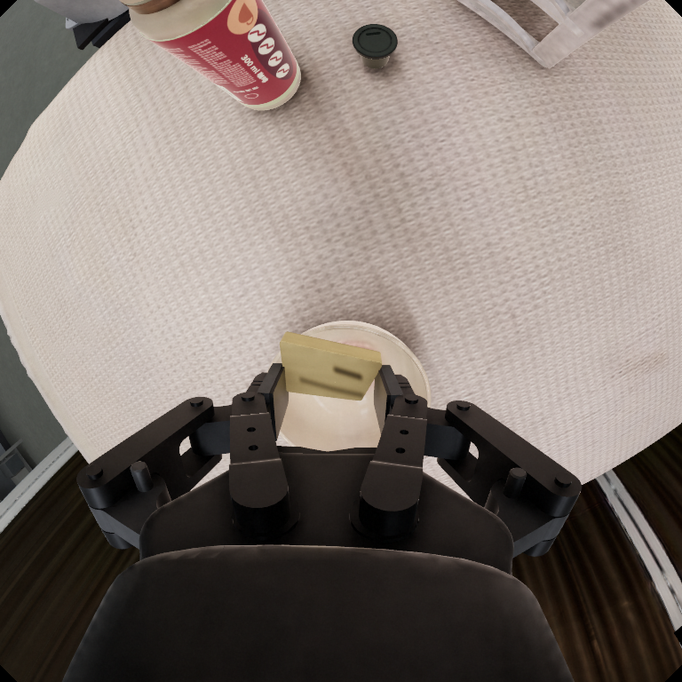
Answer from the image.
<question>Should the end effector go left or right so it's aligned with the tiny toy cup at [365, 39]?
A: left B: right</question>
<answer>B</answer>
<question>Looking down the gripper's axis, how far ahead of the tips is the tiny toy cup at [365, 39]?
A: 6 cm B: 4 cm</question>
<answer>A</answer>
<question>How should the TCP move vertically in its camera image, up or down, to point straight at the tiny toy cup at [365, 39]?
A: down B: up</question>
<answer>B</answer>
